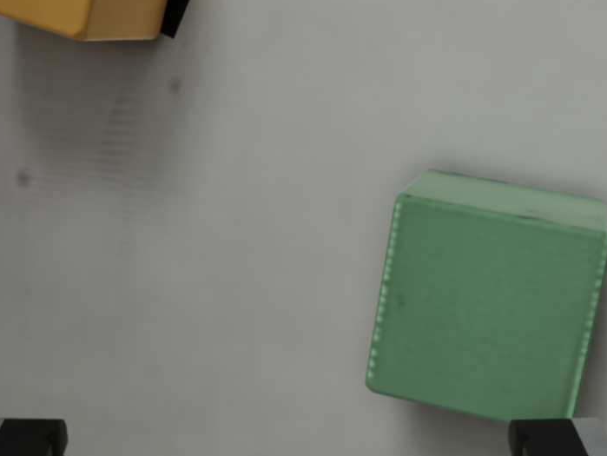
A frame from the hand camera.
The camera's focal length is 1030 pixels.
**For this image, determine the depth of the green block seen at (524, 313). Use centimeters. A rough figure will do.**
22 cm

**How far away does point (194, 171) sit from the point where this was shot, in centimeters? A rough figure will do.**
29 cm

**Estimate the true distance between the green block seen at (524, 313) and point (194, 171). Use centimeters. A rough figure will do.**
11 cm

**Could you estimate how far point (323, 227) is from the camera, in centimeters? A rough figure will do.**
28 cm

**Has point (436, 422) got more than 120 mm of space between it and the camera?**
Yes

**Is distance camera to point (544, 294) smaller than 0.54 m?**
Yes

